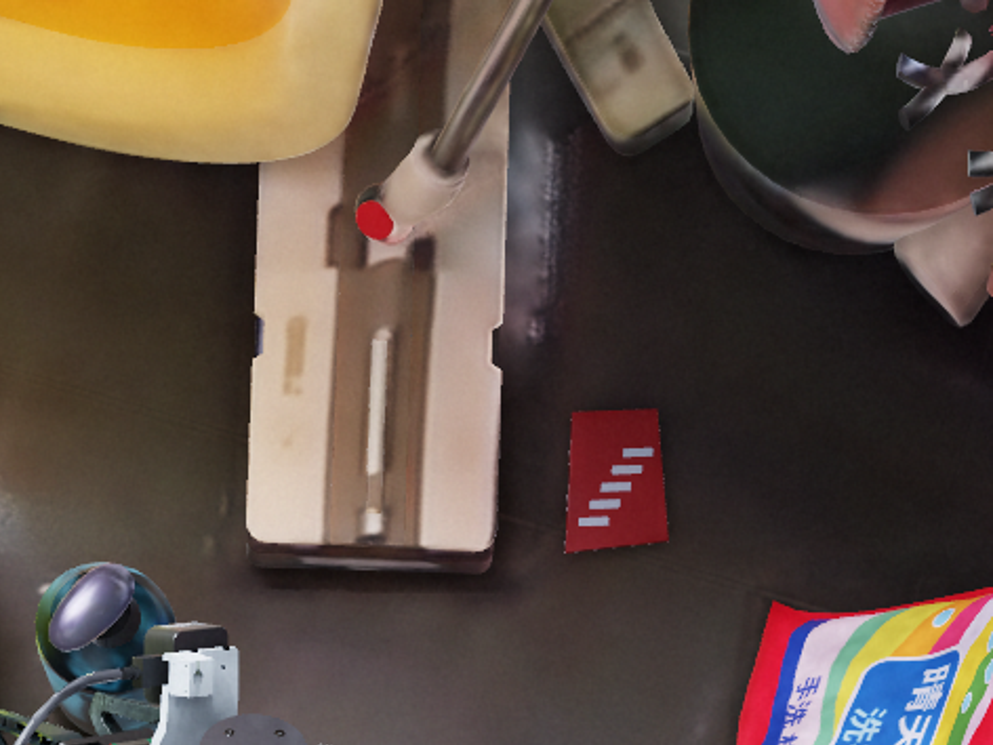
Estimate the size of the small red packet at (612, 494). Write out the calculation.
Real size ≈ 8.3 cm
Opposite edges: (606, 410), (617, 546)
Size in pixels = √((617 - 606)² + (546 - 410)²) = 136 px
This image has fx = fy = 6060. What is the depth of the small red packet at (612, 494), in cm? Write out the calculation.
Depth = focal length × real size / size in pixels = 6060 × 8.3 / 136 = 369.8 cm
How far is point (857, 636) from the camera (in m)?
3.494
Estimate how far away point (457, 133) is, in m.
3.443
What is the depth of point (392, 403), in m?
3.587
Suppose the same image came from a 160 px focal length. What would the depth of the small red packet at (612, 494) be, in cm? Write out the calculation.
Depth = focal length × real size / size in pixels = 160 × 8.3 / 136 = 9.8 cm
